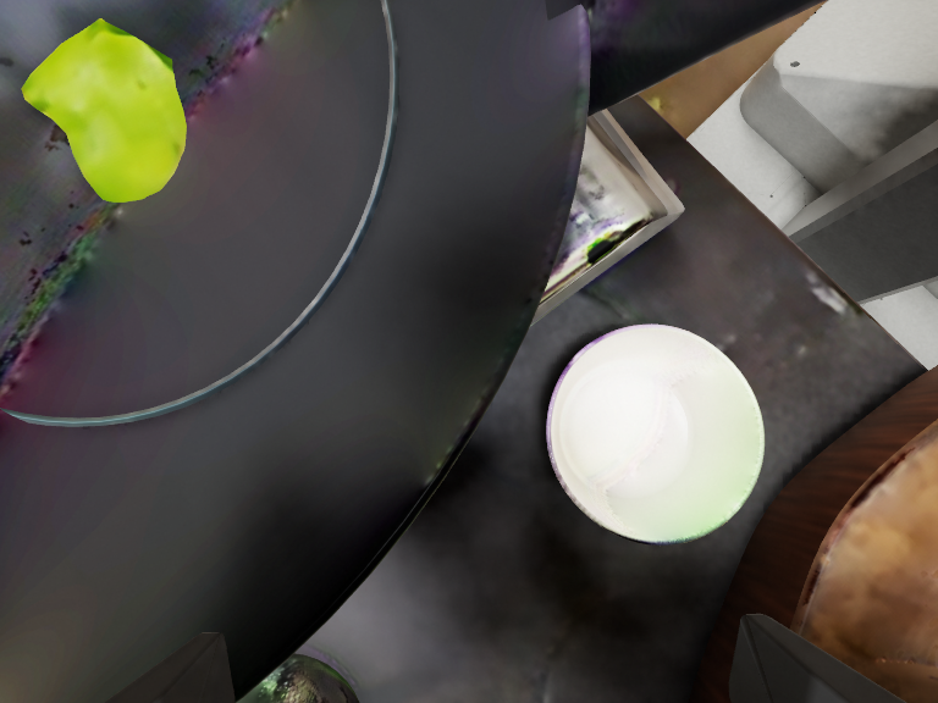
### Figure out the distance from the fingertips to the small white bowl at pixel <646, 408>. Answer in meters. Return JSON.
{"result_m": 0.303}

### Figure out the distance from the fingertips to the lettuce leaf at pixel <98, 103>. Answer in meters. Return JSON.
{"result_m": 0.259}

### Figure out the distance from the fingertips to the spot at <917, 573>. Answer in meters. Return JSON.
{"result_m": 0.295}

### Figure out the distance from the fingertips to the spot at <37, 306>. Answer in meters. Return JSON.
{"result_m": 0.237}

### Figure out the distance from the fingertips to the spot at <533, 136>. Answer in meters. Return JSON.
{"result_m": 0.122}

